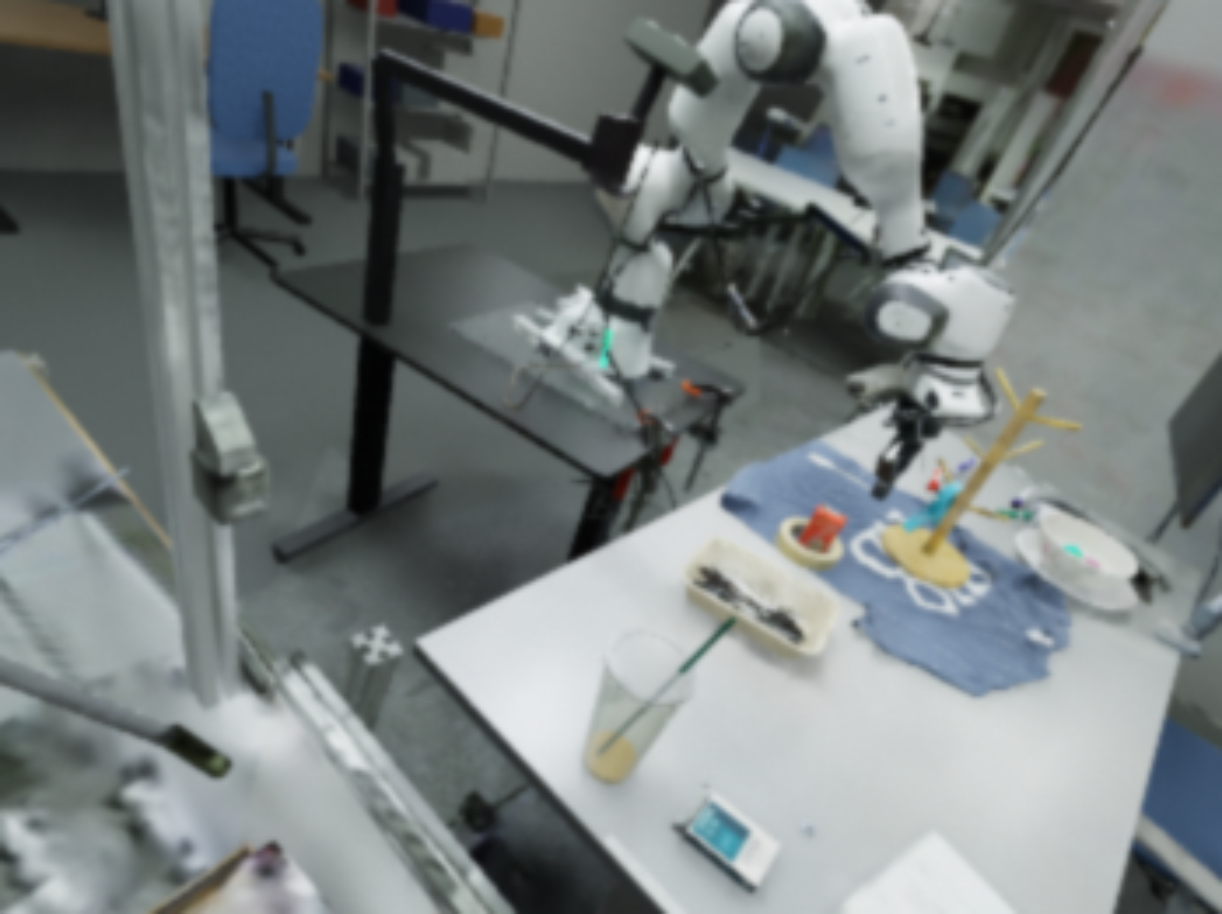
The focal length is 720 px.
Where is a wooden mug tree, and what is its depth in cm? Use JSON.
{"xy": [926, 558], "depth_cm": 130.0}
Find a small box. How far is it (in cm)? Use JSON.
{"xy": [733, 859], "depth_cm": 73.4}
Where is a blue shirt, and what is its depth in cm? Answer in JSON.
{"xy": [950, 628], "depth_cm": 117.5}
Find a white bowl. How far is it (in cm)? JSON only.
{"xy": [1104, 548], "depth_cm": 142.3}
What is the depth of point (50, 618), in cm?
79.3
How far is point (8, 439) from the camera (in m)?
1.01
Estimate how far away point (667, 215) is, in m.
1.20
